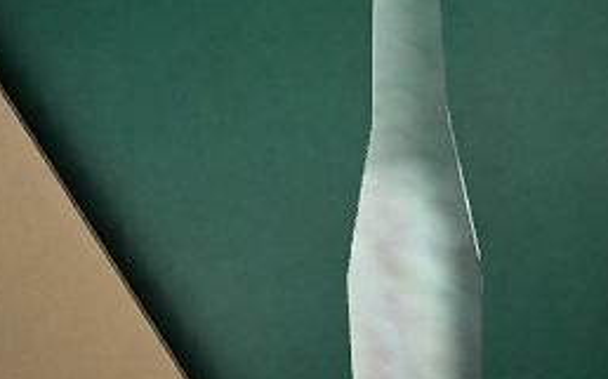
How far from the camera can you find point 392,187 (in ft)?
0.327

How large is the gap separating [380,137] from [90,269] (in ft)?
0.435

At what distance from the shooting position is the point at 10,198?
0.733 ft

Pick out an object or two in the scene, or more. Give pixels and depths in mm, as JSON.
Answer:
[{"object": "silver tweezers", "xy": [425, 267], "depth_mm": 102}]

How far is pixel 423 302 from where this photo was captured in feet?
0.339

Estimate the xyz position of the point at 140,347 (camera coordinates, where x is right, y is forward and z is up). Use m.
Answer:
(-0.026, 0.225, -0.025)

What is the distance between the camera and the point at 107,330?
22.5 cm

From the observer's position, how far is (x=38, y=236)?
0.735 ft

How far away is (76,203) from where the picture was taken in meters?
0.225

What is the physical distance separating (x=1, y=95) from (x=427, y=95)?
0.136 m

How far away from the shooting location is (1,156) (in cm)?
22.3

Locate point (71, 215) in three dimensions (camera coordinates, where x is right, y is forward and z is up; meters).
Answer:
(-0.036, 0.223, -0.004)

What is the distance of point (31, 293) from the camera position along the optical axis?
0.225 meters
